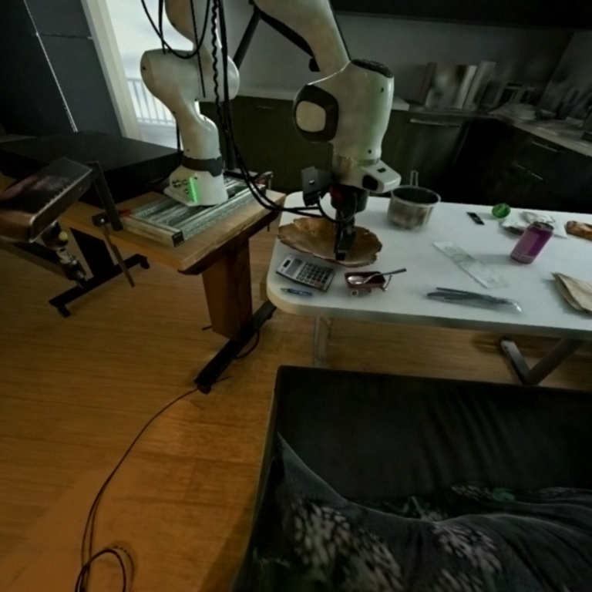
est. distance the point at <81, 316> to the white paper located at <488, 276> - 76.7 in
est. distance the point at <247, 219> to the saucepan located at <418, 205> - 23.1 in
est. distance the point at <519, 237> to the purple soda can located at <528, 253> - 8.8 in
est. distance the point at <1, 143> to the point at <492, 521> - 73.4 in
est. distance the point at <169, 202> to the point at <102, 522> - 42.8 in
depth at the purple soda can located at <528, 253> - 34.0 in
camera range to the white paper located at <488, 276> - 32.6 in
